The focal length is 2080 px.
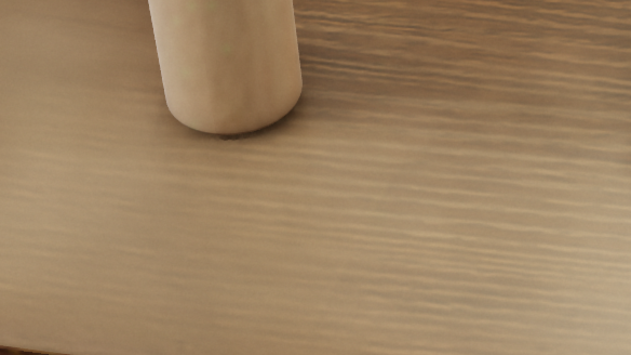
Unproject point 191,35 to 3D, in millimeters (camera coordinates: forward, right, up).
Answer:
(418, -25, 29)

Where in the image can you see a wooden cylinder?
[251, 38]

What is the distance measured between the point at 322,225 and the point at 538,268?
0.045 m

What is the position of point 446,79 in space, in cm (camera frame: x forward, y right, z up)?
(44.4, 2.8, 2.1)

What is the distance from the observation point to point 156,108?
44.5cm

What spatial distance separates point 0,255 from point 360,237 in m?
0.072

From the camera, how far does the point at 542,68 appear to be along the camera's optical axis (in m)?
0.443

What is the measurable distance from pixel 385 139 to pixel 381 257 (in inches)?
1.39

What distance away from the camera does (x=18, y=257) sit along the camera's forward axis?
41.4cm

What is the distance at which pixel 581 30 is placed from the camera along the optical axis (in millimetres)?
452

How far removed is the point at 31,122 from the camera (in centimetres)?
44.5

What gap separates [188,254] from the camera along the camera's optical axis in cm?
41.0

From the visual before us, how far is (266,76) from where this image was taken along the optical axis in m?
0.428

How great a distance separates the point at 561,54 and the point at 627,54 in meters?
0.014

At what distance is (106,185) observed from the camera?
42.8 centimetres
